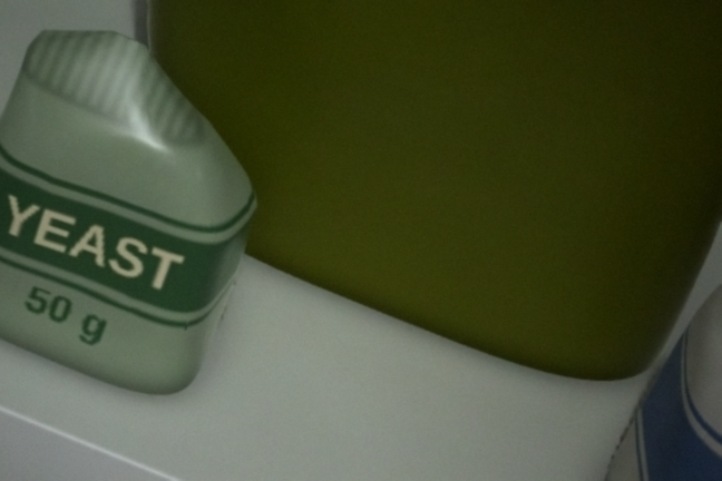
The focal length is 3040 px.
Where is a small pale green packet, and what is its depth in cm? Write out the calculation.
Position in the image: (84, 165)
Edges: (51, 360), (164, 71)
Size in the image = √((164 − 51)² + (360 − 71)²) = 310 px
Actual size ≈ 6.0 cm
Depth = focal length × actual size ÷ size in the image = 3040 × 6.0 ÷ 310 = 58.8 cm
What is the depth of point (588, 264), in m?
0.60
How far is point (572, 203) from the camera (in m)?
0.60
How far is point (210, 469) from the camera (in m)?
0.56
